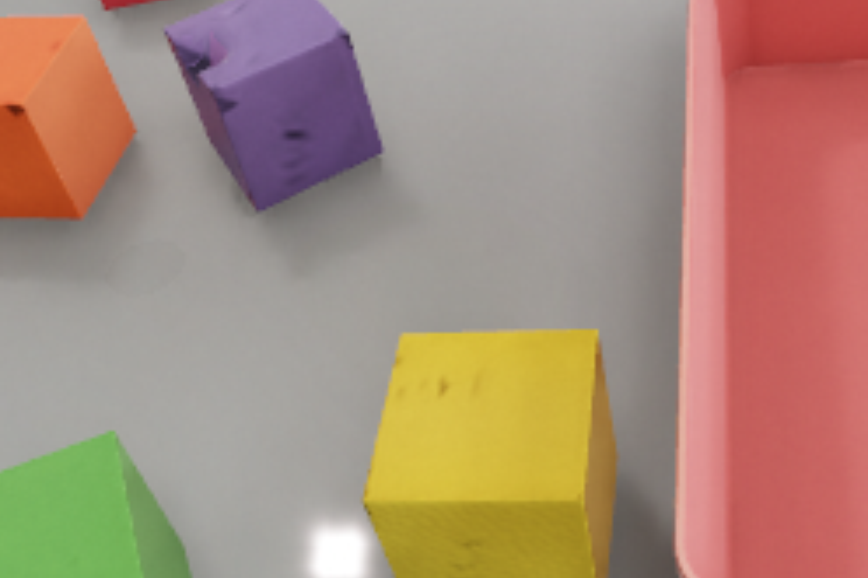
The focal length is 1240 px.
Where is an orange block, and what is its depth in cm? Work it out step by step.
Position in the image: (15, 106)
Edge pixels: (14, 18), (14, 216)
Apparent size = 216 - 18 = 198 px
Physical size: about 8.1 cm
Depth = focal length * physical size / apparent size = 1240 * 8.1 / 198 = 50.7 cm
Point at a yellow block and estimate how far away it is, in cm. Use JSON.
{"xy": [474, 537], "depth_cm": 33.2}
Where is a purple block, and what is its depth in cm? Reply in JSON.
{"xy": [257, 50], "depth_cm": 47.2}
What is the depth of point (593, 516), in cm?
33.4
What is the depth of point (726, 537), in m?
0.36
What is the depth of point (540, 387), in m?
0.34
